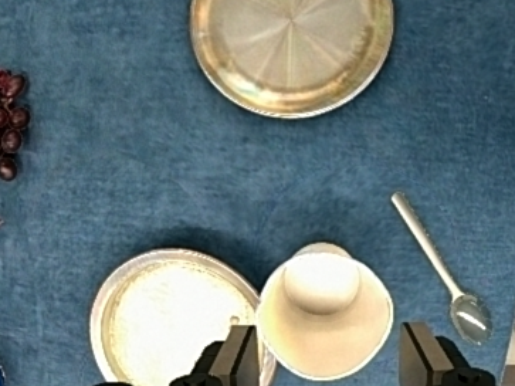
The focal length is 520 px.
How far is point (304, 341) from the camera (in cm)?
32.8
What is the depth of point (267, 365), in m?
0.341
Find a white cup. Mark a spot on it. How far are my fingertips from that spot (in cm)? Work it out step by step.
Where the fingertips would meet: pixel (329, 360), depth ≈ 14.8 cm
White cup: pixel (325, 294), depth ≈ 36.8 cm
Ahead = object depth - fingertip depth = 36.8 - 14.8 = 22.0 cm
Right of the fingertips ≈ 0.2 cm
Down from the fingertips ≈ 1.5 cm
Total distance = sqrt(ahead^2 + right^2 + down^2) = sqrt(22.0^2 + 0.2^2 + 1.5^2) = 22.1 cm
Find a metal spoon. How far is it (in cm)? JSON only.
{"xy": [477, 328], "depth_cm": 37.6}
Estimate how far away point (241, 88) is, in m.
0.347
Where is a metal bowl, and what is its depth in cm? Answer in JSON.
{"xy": [108, 365], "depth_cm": 34.3}
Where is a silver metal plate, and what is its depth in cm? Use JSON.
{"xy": [309, 27], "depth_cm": 34.6}
